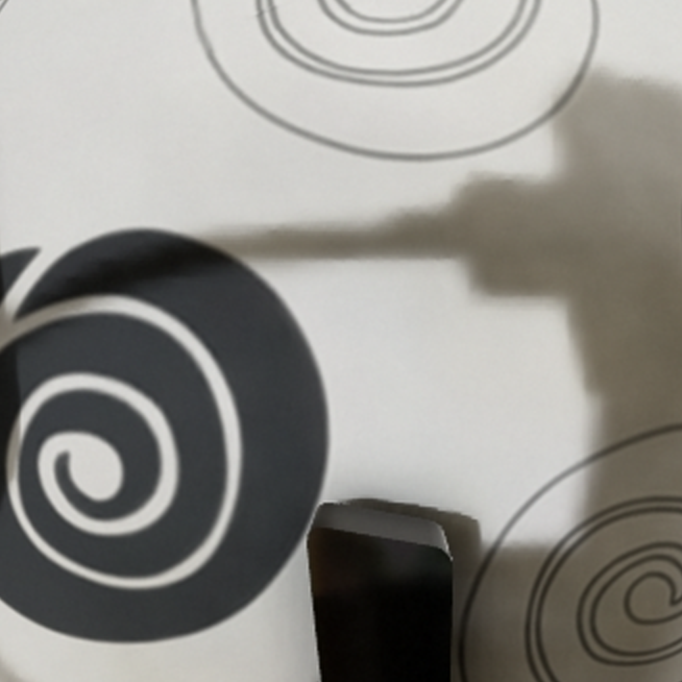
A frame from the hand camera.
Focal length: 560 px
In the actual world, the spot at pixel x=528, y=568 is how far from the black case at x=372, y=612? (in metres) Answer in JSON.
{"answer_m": 0.028}
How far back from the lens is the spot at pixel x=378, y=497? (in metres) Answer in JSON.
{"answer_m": 0.082}
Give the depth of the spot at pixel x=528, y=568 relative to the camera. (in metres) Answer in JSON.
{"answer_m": 0.080}
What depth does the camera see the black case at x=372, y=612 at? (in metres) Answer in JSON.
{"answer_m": 0.071}
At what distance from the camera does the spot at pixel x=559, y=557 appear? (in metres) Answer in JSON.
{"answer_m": 0.080}
